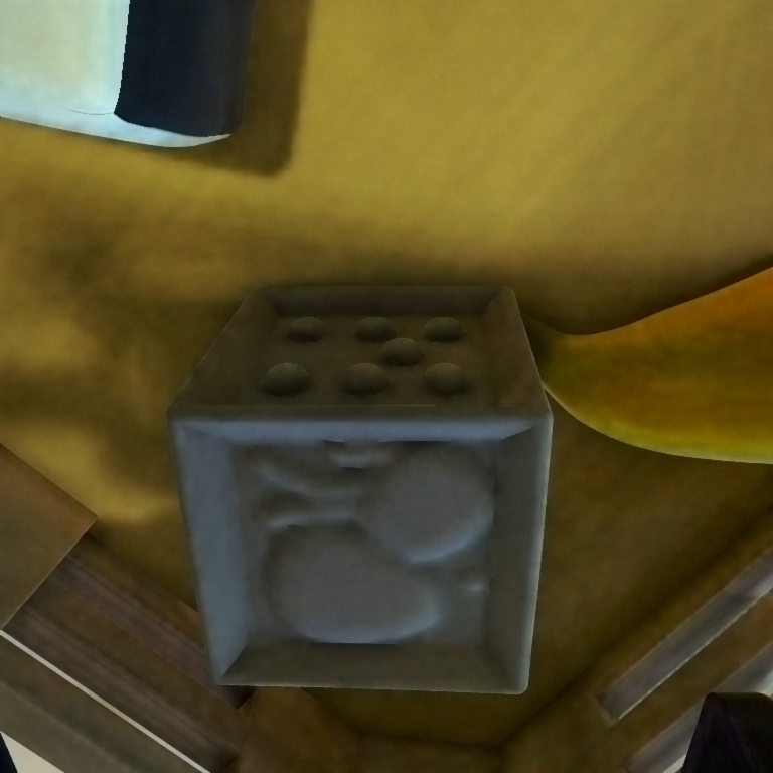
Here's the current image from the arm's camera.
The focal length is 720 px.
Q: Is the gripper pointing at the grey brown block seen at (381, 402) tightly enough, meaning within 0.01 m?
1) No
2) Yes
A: 1
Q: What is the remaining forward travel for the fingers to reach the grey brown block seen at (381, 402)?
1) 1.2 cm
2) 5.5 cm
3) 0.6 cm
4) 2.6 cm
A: 4
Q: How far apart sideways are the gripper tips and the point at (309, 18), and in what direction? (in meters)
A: Left: 0.011 m
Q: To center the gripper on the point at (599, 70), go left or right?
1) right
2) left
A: 1
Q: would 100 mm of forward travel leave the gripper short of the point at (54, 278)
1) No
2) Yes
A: 1
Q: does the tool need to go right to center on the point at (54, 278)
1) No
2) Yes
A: 1
